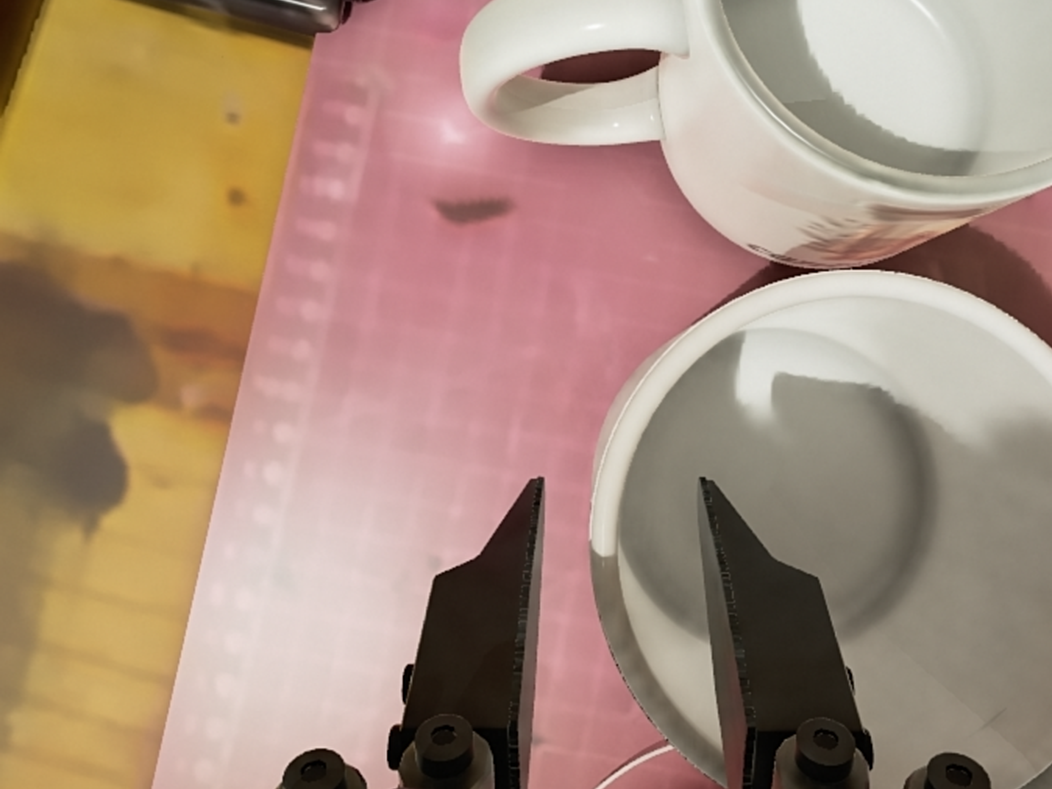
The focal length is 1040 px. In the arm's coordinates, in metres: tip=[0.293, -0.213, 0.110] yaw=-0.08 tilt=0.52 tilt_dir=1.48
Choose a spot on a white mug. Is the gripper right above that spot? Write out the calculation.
White mug: pixel (895, 81)
Where the gripper would land: (614, 461)
Gap right in the picture ≈ 0.069 m
Gap up in the picture ≈ 0.092 m
Picture right, in the arm's axes = (cos(yaw), sin(yaw)) = (cos(-0.08), sin(-0.08)) = (0.997, -0.080)
Picture up, in the arm's axes = (-sin(yaw), cos(yaw)) = (0.080, 0.997)
Move = gap right × picture right + gap up × picture up = 0.069 × (0.997, -0.080) + 0.092 × (0.080, 0.997) = (0.076, 0.086) m
Goal = tip + move = (0.293, -0.213) + (0.076, 0.086) = (0.369, -0.127) m
Distance to move = √(0.076² + 0.086²) = 0.115 m
Lined up (within 0.02 m)? 0.115 ≥ 0.02, so no
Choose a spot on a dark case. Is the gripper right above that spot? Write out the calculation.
Dark case: pixel (230, 0)
Where the gripper would land: (614, 461)
Gap right in the picture ≈ -0.095 m
Gap up in the picture ≈ 0.113 m
Picture right, in the arm's axes = (cos(yaw), sin(yaw)) = (cos(-0.08), sin(-0.08)) = (0.997, -0.080)
Picture up, in the arm's axes = (-sin(yaw), cos(yaw)) = (0.080, 0.997)
Move = gap right × picture right + gap up × picture up = -0.095 × (0.997, -0.080) + 0.113 × (0.080, 0.997) = (-0.086, 0.120) m
Goal = tip + move = (0.293, -0.213) + (-0.086, 0.120) = (0.207, -0.093) m
Distance to move = √((-0.086)² + 0.120²) = 0.148 m
Lined up (within 0.02 m)? 0.148 ≥ 0.02, so no
